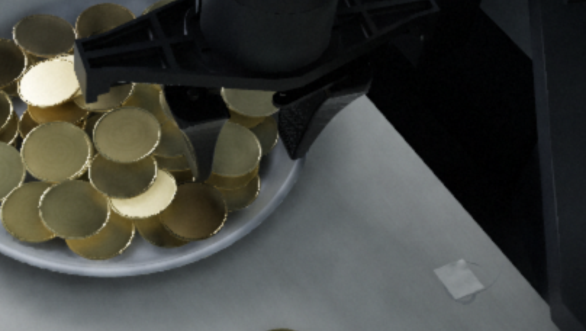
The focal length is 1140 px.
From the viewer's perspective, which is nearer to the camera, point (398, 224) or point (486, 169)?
point (398, 224)

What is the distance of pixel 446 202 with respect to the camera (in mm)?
583

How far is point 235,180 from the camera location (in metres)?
0.57

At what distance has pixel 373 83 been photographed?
3.139ft

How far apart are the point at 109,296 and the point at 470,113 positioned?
438 mm

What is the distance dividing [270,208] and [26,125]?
0.13 m

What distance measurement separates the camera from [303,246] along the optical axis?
559 millimetres

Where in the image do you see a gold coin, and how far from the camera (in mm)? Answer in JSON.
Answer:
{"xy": [64, 151], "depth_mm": 563}

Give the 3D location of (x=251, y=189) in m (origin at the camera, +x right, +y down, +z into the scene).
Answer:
(-0.021, 0.012, 0.569)

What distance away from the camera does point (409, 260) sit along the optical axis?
56.1 cm

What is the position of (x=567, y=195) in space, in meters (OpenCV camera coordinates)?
(0.137, 0.015, 0.567)

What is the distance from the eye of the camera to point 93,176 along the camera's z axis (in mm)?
559

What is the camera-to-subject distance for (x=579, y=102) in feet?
1.98

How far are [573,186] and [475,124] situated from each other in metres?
0.33

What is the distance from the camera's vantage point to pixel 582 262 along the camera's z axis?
54.5cm

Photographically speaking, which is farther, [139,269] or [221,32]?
[139,269]

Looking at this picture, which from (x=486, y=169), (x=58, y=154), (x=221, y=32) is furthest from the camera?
(x=486, y=169)

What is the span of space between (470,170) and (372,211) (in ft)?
1.17
